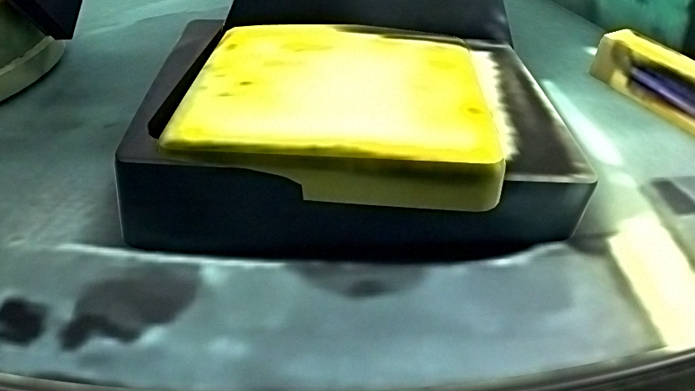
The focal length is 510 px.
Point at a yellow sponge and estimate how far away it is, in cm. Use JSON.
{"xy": [381, 126], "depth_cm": 8.9}
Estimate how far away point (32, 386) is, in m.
0.064
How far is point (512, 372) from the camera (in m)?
0.073
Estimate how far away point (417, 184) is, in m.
0.084
